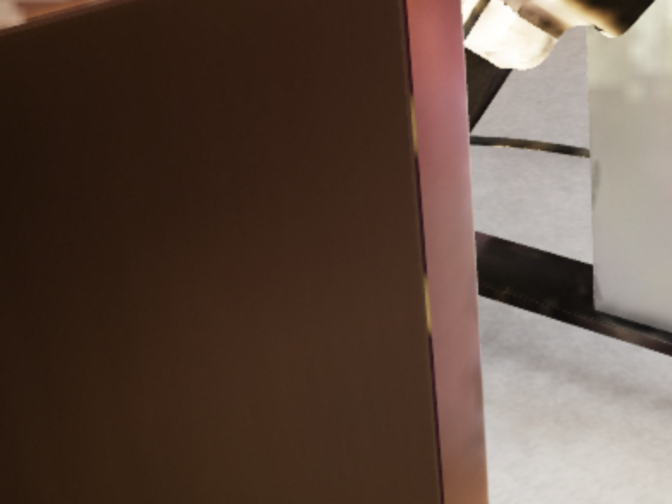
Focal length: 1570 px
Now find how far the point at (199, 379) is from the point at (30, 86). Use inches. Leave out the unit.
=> 3.0
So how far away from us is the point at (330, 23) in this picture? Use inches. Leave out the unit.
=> 11.7
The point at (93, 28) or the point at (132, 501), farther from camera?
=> point at (132, 501)
